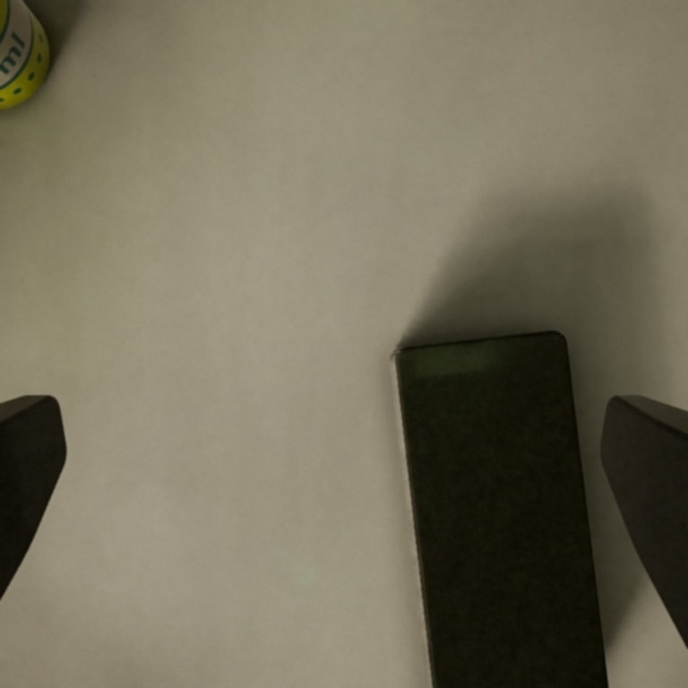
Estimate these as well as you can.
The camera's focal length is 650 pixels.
Is the dark grey block at (x=517, y=585) more in the foreground than the spot at pixel (x=454, y=322)?
(A) No
(B) Yes
B

Distance from the dark grey block at (x=517, y=585) to the spot at pixel (x=284, y=184)?
(A) 24cm
(B) 15cm
B

How far into the scene is the spot at pixel (x=284, y=184), counting from the camera?
(A) 22cm
(B) 11cm
A

I want to know how far the spot at pixel (x=49, y=590) is from the camera.
(A) 42cm
(B) 22cm
(C) 82cm
B

How far off is the spot at pixel (x=49, y=590) from the spot at pixel (x=96, y=236)?
(A) 92cm
(B) 24cm
(C) 12cm
(D) 47cm
C

Estimate the camera's range to the spot at pixel (x=96, y=236).
(A) 33cm
(B) 49cm
(C) 15cm
(D) 22cm
D

Estimate the camera's range to the spot at pixel (x=14, y=183).
(A) 38cm
(B) 22cm
(C) 7cm
(D) 13cm
B

